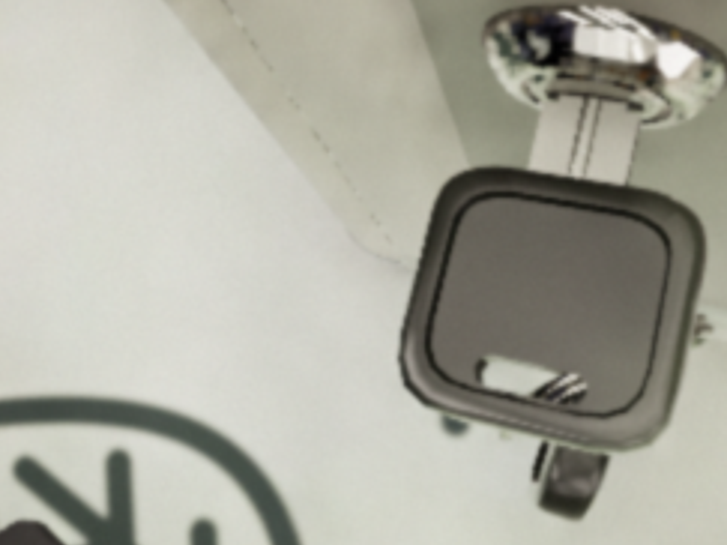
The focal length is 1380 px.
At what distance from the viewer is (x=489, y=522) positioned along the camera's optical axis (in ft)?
0.836

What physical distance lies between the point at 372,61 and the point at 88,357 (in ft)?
0.517

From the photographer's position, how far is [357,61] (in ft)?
0.428

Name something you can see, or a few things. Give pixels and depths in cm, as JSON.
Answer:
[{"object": "dark grey keys", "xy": [548, 262], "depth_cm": 11.6}]

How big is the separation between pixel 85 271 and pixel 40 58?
1.89 inches

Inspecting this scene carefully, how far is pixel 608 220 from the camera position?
0.115 metres

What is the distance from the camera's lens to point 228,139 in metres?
0.276

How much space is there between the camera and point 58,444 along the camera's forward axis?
27.0cm

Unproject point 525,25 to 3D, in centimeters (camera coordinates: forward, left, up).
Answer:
(11.3, -1.3, 2.0)

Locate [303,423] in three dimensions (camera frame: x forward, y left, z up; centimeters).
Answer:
(26.3, 1.2, -2.8)

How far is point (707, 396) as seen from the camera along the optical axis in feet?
0.830

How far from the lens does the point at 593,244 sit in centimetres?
11.5

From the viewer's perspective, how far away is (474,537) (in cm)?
25.5
